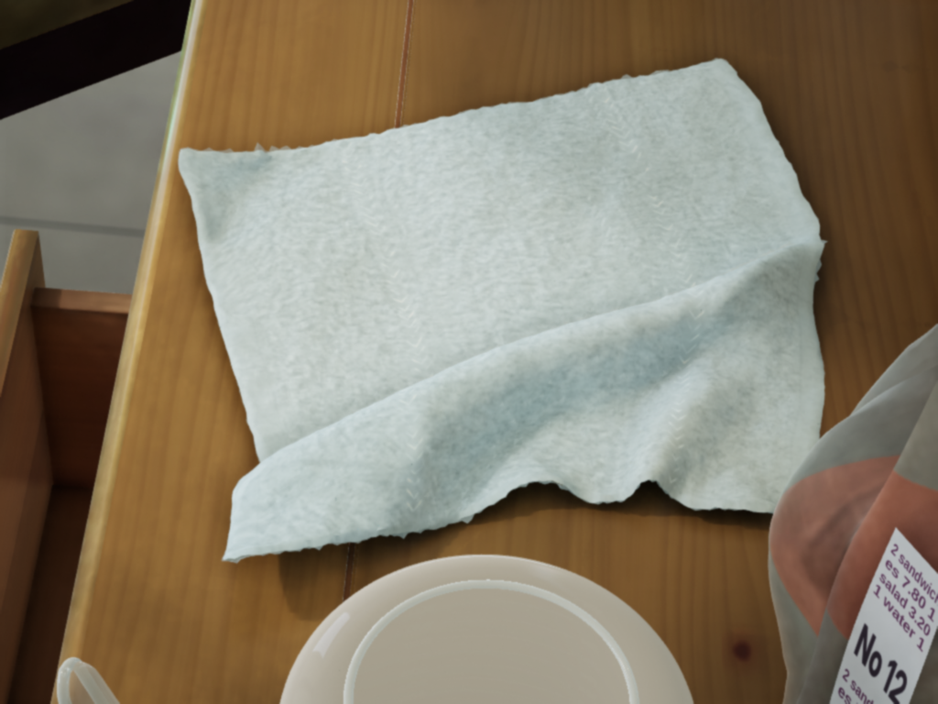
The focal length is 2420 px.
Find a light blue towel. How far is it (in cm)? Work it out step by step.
Position in the image: (441, 297)
Opposite edges: (224, 343), (817, 277)
Span in pixels = √((817 − 224)² + (343 − 277)²) = 597 px
True span ≈ 20.8 cm
Distance from the camera = focal length × true span ÷ span in pixels = 2420 × 20.8 ÷ 597 = 84.3 cm
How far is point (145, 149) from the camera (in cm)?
212.2
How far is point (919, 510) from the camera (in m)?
0.586
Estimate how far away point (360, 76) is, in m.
0.923
